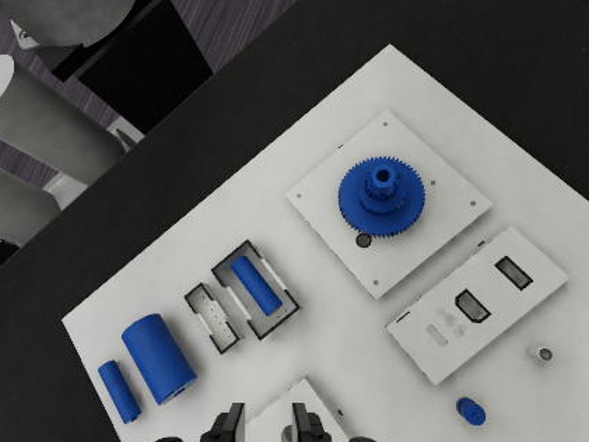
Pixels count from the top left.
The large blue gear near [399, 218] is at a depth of 24.2 cm.
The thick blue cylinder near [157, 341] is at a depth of 23.8 cm.
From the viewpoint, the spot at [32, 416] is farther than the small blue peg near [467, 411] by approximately 6.8 cm.
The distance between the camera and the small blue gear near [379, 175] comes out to 22.8 cm.
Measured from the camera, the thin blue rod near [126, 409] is 24.3 cm away.
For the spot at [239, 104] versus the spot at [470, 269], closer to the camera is the spot at [470, 269].
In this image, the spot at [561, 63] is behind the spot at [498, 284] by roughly 4.8 cm.
